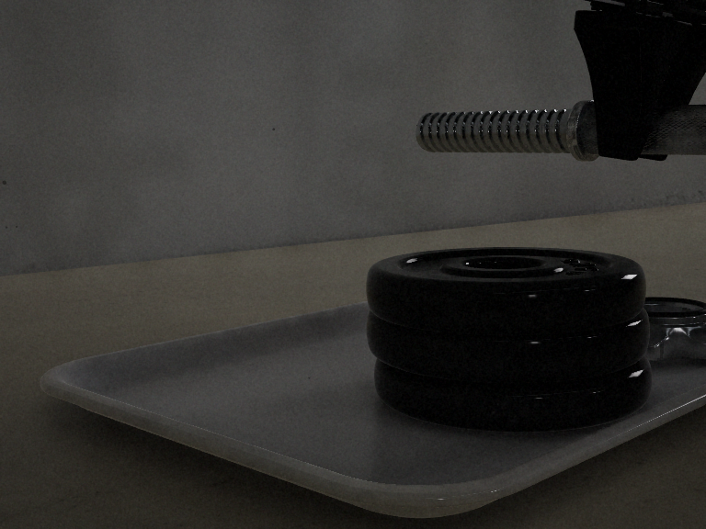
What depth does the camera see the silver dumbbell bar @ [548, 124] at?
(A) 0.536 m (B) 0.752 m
(A) 0.536 m
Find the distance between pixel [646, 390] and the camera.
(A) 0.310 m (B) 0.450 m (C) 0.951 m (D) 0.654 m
(A) 0.310 m
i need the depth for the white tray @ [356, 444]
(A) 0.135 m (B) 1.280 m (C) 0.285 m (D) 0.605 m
(C) 0.285 m
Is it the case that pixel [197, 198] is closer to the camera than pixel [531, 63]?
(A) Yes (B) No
(A) Yes
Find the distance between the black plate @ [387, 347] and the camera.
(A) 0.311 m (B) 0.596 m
(A) 0.311 m
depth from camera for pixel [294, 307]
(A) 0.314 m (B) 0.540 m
(B) 0.540 m
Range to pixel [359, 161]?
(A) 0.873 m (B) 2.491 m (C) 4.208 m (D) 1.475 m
(A) 0.873 m
